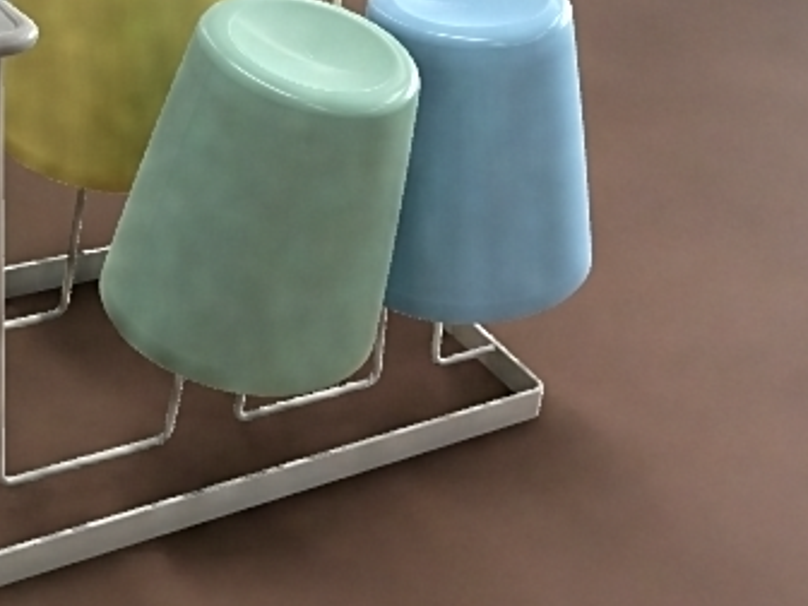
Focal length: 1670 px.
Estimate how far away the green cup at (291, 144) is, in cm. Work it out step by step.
Physical size ≈ 10.4 cm
Edge pixels: (211, 387), (337, 7)
Size in pixels = √((337 − 211)² + (387 − 7)²) = 400 px
Depth = focal length × physical size / size in pixels = 1670 × 10.4 / 400 = 43.4 cm
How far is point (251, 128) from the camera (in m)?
0.401
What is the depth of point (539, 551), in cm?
51.3
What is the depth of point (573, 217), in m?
0.487
